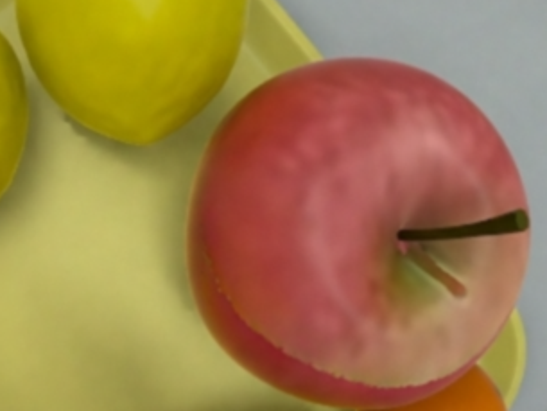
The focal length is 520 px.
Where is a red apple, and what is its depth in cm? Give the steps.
Pixel: (404, 194)
Edge pixels: (357, 57), (357, 409)
Apparent size = 409 - 57 = 352 px
Actual size ≈ 7.0 cm
Distance from the camera = focal length · actual size / apparent size = 520 · 7.0 / 352 = 10.3 cm
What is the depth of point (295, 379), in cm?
9.3
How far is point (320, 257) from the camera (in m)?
0.087
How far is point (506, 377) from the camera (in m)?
0.165
